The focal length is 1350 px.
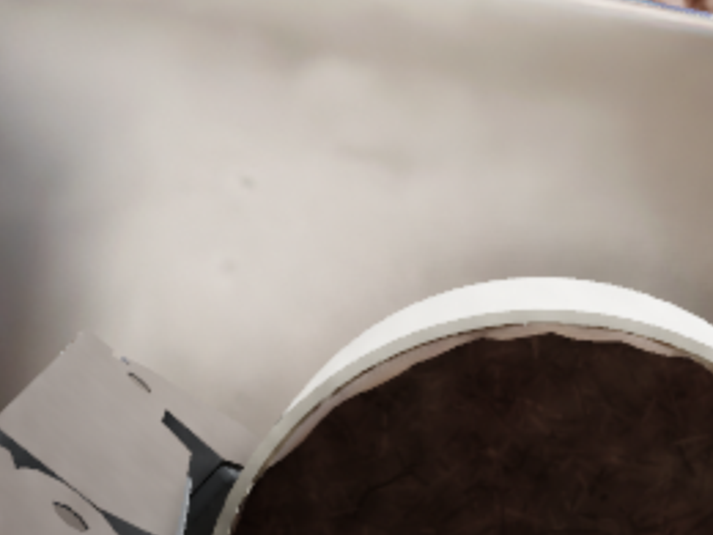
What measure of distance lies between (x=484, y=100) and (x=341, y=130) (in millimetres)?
24

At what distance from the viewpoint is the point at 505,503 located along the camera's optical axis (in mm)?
170

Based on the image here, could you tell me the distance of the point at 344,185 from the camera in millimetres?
229

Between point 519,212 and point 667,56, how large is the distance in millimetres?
36

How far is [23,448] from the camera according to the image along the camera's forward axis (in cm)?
12.8

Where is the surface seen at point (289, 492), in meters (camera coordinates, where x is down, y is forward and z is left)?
(0.028, 0.173, 0.008)

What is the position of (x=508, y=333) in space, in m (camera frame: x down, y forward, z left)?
(0.009, 0.174, -0.020)

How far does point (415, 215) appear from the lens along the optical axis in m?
0.228

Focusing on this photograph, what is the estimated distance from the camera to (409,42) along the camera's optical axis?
0.225 meters

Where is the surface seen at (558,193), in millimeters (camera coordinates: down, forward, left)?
(-12, 224, -34)

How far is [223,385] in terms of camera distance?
0.773ft

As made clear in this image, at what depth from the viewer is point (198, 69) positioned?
0.754 ft

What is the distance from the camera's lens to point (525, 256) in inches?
8.91

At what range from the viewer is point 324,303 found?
0.232 metres

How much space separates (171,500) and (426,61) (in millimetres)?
102
